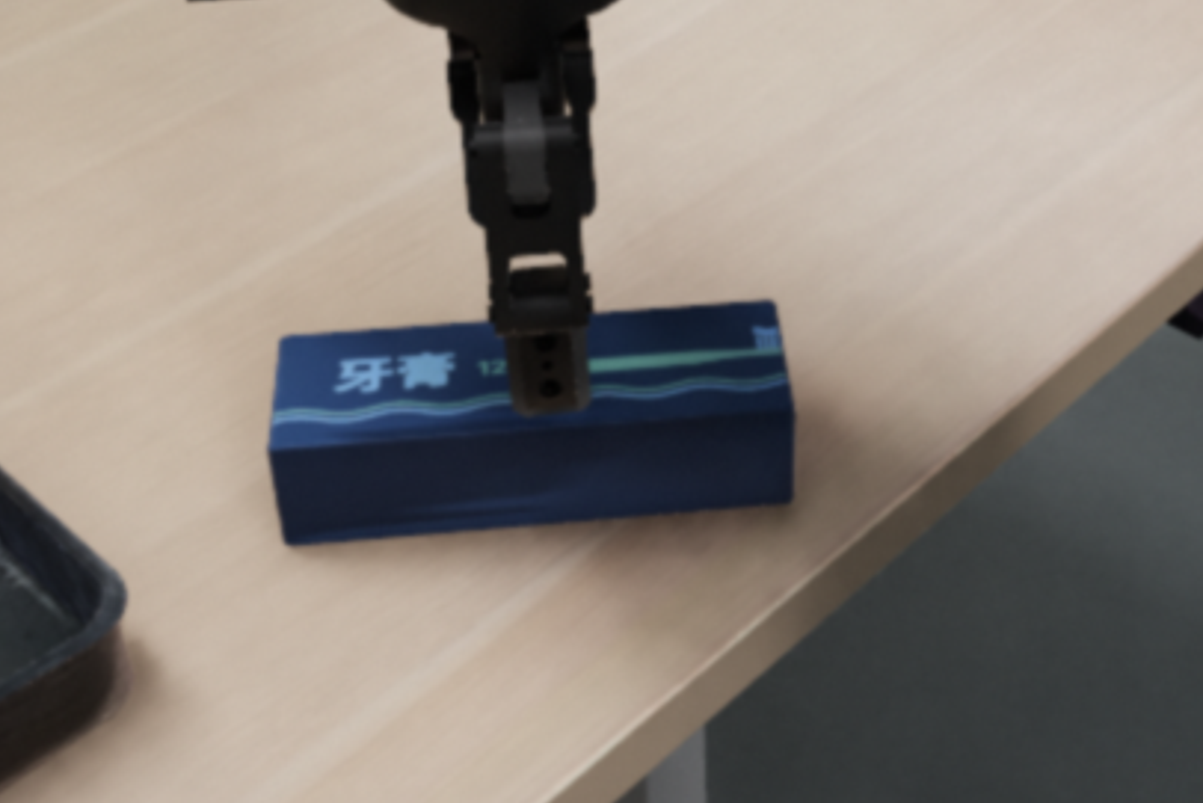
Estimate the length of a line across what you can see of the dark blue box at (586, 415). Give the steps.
Physical span ~ 15.4 cm
Edges: (266, 443), (793, 398)
Span in pixels = sqrt((793 - 266)**2 + (443 - 398)**2) = 529 px
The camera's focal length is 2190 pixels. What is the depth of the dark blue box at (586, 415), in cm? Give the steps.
Depth = focal length * physical span / span in pixels = 2190 * 15.4 / 529 = 63.8 cm
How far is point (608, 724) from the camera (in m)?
0.60
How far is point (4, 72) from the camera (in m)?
0.87
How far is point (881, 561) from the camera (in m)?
0.69
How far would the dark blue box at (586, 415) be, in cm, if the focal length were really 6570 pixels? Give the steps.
Depth = focal length * physical span / span in pixels = 6570 * 15.4 / 529 = 191.3 cm
